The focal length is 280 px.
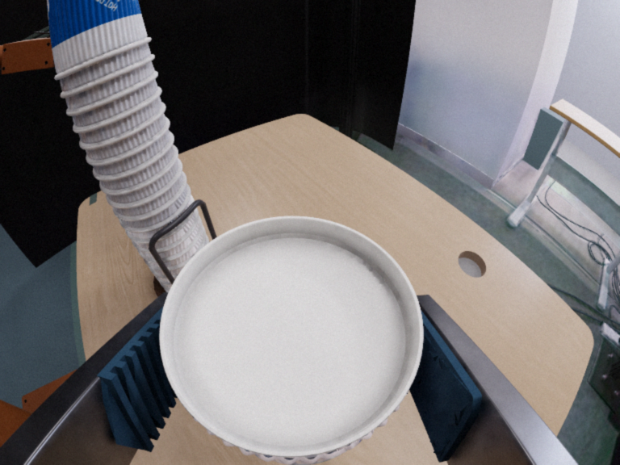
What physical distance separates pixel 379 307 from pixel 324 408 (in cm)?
2.6

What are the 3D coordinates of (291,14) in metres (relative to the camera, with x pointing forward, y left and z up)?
(1.189, 0.101, 1.209)

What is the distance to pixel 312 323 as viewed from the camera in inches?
2.33

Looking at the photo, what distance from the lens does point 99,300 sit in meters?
0.300

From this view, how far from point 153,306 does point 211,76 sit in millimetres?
1450

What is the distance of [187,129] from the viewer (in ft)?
4.272

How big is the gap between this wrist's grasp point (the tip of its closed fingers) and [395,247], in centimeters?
31.8

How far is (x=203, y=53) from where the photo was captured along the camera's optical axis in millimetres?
1077

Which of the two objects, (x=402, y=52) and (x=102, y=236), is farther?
(x=402, y=52)

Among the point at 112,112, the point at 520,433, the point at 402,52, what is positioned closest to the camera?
the point at 520,433

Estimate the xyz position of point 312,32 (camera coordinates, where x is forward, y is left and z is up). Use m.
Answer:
(1.409, -0.018, 1.250)

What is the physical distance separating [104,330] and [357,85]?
1.851 meters

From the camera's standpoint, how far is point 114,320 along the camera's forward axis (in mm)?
283

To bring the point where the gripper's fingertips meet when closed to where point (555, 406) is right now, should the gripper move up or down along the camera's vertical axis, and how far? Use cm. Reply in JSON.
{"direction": "down", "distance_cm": 18.4}

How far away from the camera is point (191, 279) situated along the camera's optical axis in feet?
0.209

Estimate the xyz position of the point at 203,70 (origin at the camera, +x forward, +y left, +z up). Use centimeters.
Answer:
(113.7, 53.3, 80.6)

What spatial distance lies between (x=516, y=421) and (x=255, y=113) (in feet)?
5.448

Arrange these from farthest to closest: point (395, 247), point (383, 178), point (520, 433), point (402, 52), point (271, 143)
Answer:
point (402, 52), point (271, 143), point (383, 178), point (395, 247), point (520, 433)

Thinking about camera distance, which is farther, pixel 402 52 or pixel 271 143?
pixel 402 52

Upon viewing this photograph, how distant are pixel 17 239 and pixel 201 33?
143.5 centimetres

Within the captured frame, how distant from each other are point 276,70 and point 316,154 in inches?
45.38

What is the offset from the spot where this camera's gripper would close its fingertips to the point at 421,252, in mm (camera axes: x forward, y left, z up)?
(286, -162, 2)

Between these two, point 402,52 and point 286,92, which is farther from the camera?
point 286,92

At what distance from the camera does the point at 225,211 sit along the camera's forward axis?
0.420 meters

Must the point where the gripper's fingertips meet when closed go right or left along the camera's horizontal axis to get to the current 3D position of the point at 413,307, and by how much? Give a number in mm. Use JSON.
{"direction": "right", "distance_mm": 27}

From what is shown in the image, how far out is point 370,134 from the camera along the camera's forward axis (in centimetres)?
180.5

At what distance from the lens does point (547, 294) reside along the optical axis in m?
0.303
